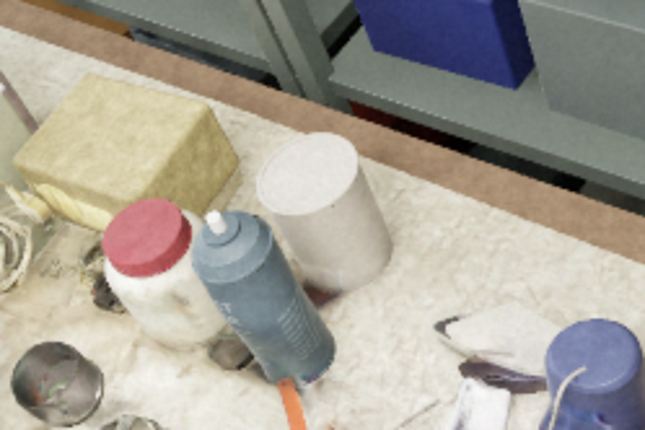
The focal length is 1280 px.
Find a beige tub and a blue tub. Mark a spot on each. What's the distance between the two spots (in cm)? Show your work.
Beige tub: pixel (332, 211), depth: about 109.4 cm
Blue tub: pixel (620, 361), depth: about 94.5 cm
Difference across the image: about 24.4 cm
Depth difference = 109.4 - 94.5 = 14.9 cm
Straight-line distance = sqrt(difference across the image^2 + depth difference^2) = sqrt(24.4^2 + 14.9^2) = 28.6 cm
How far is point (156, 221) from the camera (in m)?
1.139
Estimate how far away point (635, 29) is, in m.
1.096
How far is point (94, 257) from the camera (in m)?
1.296
